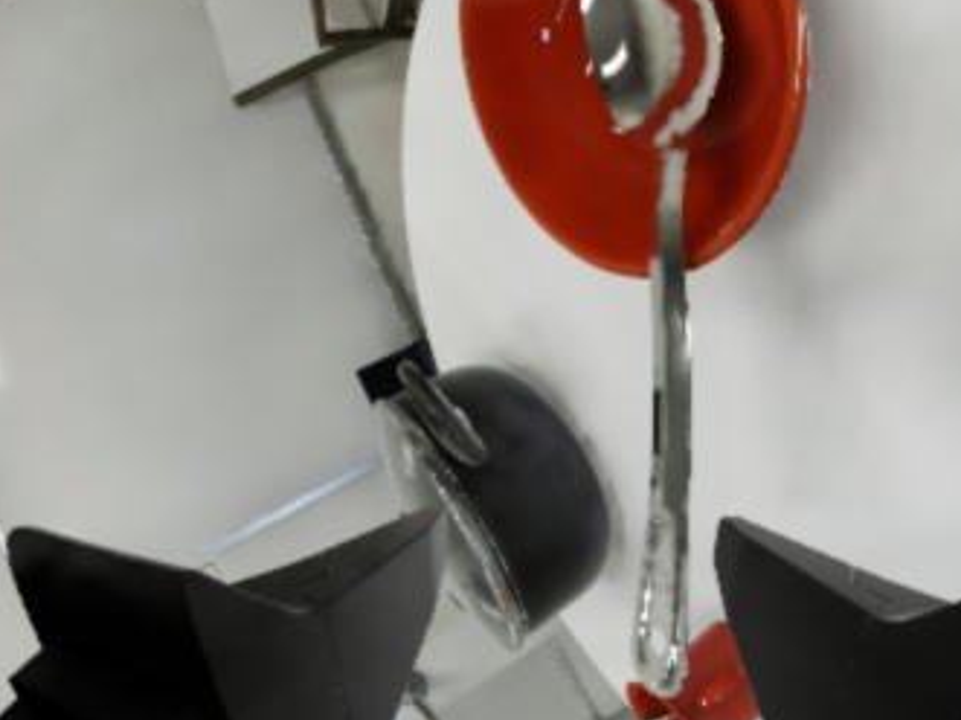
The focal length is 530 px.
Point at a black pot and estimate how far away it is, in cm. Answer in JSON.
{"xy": [564, 529], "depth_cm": 37.3}
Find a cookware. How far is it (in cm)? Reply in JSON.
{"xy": [396, 439], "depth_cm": 38.7}
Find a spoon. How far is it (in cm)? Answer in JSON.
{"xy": [645, 1], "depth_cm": 16.4}
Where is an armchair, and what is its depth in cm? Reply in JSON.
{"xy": [268, 13], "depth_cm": 100.8}
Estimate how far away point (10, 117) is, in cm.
79.7
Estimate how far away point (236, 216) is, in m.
1.105
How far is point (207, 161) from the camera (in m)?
1.067
